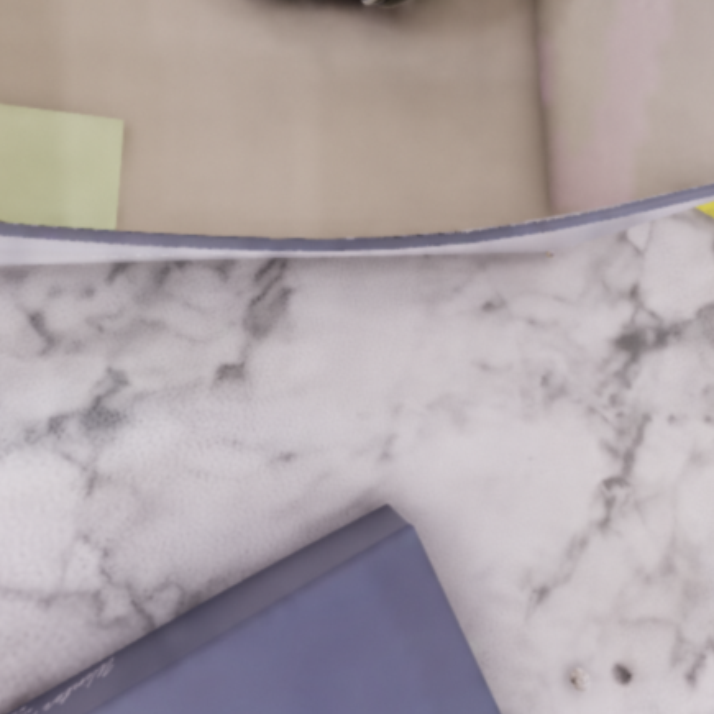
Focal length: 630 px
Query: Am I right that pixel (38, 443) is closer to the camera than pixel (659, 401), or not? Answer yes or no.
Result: Yes
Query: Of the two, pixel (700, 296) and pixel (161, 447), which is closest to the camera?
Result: Pixel (161, 447)
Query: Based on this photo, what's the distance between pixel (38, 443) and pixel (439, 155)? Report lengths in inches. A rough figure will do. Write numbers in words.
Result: Eight inches
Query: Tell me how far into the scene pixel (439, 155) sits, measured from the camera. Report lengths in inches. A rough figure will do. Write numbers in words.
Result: Ten inches
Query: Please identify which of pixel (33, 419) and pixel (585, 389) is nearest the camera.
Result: Pixel (33, 419)
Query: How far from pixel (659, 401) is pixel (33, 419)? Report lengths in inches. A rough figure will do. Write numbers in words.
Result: Eleven inches
